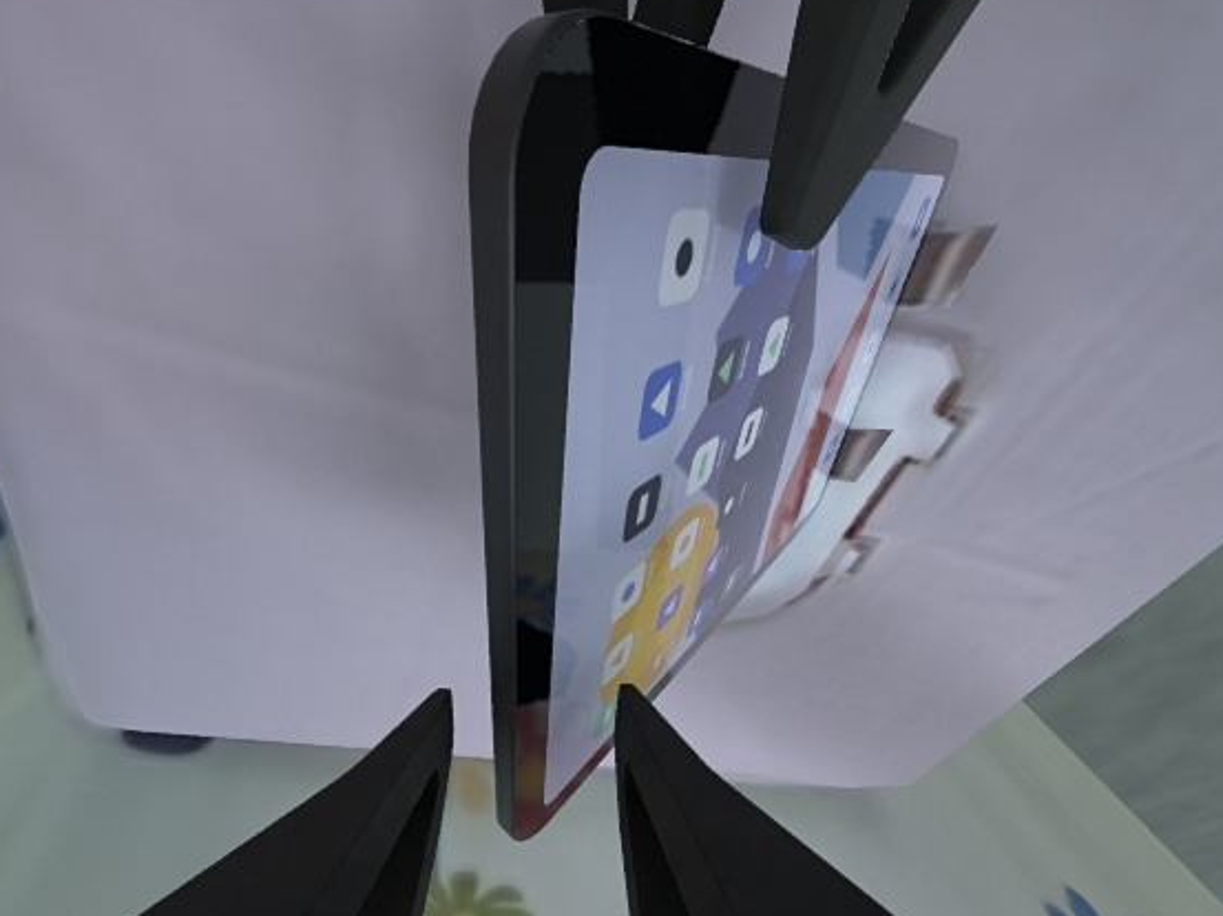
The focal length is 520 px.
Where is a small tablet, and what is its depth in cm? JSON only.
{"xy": [644, 275], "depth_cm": 6.3}
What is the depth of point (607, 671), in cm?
11.1
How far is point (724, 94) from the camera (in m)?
0.060
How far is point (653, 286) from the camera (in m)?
0.065
